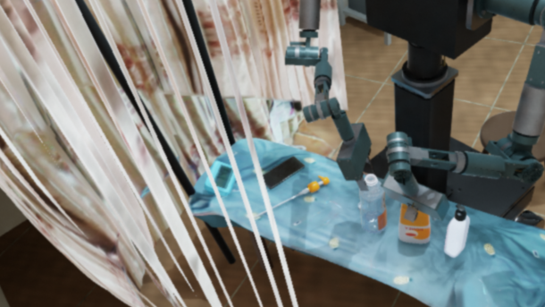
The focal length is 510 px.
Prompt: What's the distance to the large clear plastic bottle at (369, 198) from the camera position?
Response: The distance between the lens and the large clear plastic bottle at (369, 198) is 1.54 m.

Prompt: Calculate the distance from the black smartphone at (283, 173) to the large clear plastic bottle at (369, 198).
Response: The estimated distance from the large clear plastic bottle at (369, 198) to the black smartphone at (283, 173) is 0.47 m.

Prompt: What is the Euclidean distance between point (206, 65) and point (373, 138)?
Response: The straight-line distance between point (206, 65) and point (373, 138) is 1.10 m.

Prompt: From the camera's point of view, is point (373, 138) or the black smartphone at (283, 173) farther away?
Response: Looking at the black smartphone at (283, 173) and point (373, 138), the one further back is point (373, 138).

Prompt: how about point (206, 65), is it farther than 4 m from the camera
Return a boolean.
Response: False

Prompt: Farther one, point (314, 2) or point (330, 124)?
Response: From the camera's viewpoint, the farther of point (314, 2) and point (330, 124) is point (330, 124).

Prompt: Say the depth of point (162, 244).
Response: In this image, the depth of point (162, 244) is roughly 2.39 m.

